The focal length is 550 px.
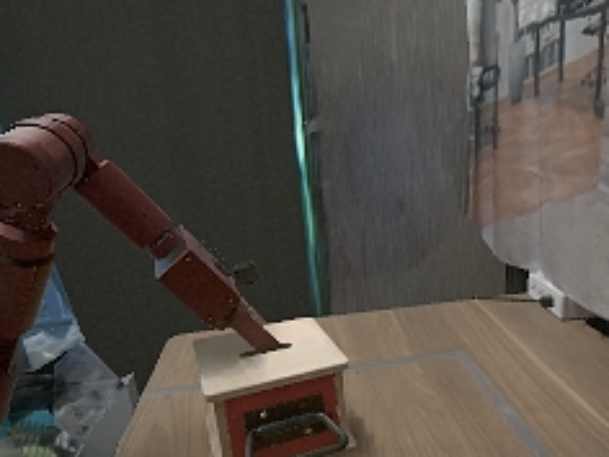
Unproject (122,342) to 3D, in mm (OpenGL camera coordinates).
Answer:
(-667, -437, -2168)

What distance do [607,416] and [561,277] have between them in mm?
323

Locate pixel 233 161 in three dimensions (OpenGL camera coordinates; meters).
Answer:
(-0.237, 0.231, -2.043)

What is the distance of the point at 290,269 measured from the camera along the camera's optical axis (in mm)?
2129

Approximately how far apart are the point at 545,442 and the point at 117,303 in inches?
72.46

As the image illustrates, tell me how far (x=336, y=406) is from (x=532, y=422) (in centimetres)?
23.6

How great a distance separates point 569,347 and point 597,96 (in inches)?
14.56

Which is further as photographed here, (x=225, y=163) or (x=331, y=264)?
(x=331, y=264)

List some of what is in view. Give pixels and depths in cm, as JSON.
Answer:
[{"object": "white power outlet box", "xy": [563, 308], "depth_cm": 85.7}, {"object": "light wooden box", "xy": [298, 355], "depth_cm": 60.0}, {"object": "drawer", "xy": [259, 432], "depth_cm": 55.5}]

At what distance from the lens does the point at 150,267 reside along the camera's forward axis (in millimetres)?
2117

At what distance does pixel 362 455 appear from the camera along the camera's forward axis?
1.915 ft

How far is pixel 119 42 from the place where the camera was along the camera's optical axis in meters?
1.965

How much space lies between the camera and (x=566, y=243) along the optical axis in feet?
2.772

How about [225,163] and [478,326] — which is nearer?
[478,326]

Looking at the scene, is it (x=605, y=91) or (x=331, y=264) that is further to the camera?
(x=331, y=264)

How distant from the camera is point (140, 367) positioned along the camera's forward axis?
218.7cm

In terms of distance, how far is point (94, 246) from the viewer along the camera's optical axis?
82.10 inches

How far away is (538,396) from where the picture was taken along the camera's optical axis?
65.1 cm
